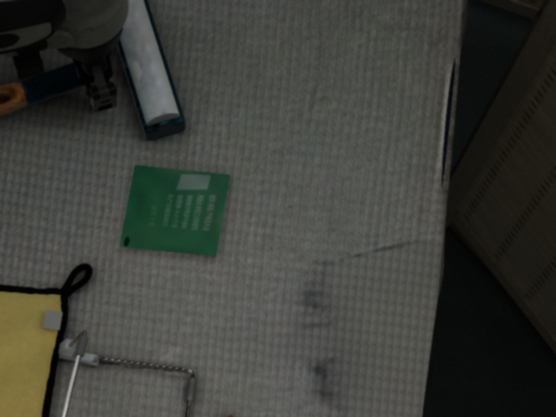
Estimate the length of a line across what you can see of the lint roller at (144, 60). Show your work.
Actual size ≈ 3.5 cm
Edges: (128, 66), (161, 56)
Size in pixels = √((161 - 128)² + (66 - 56)²) = 34 px
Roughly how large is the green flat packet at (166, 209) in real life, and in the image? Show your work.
Actual size ≈ 9.9 cm
Edges: (127, 205), (222, 215)
Size in pixels = √((222 - 127)² + (215 - 205)²) = 96 px
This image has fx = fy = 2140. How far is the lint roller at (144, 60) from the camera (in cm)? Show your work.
Depth = focal length · actual size / size in pixels = 2140 · 3.5 / 34 = 220.3 cm
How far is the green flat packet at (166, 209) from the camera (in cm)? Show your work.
Depth = focal length · actual size / size in pixels = 2140 · 9.9 / 96 = 220.7 cm
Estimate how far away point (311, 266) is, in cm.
218.8
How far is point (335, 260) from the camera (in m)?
2.190
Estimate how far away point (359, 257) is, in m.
2.191
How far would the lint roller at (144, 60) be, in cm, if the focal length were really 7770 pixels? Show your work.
Depth = focal length · actual size / size in pixels = 7770 · 3.5 / 34 = 799.9 cm
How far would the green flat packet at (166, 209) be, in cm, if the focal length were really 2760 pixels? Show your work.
Depth = focal length · actual size / size in pixels = 2760 · 9.9 / 96 = 284.6 cm
